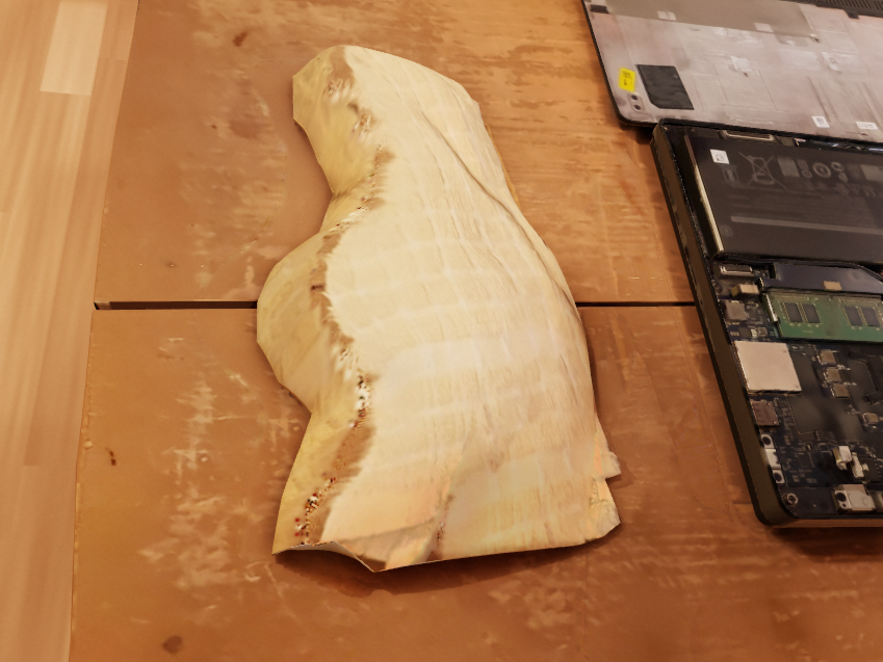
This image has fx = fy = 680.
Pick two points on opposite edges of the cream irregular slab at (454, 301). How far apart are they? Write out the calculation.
True size ≈ 15.4 cm
Opposite edges: (257, 315), (570, 294)
Apparent size = √((570 − 257)² + (315 − 294)²) = 314 px
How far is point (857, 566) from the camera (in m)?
0.327
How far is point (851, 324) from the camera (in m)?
0.365
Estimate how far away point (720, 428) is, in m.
0.348
